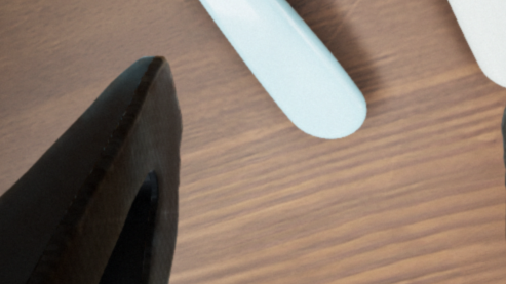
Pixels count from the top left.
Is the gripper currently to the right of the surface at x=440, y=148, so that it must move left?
no
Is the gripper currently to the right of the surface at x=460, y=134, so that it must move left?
no
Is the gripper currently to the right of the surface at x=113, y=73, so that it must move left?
yes
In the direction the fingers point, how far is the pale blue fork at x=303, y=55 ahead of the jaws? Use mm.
Projected onto the approach axis, the distance from the fingertips to the pale blue fork at x=303, y=55 comes to 60 millimetres.
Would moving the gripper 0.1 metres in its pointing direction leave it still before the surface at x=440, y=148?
no
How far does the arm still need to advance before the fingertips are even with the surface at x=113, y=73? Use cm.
Counting only the direction the gripper points, the surface at x=113, y=73 is ahead of the jaw tips by 7.4 centimetres.
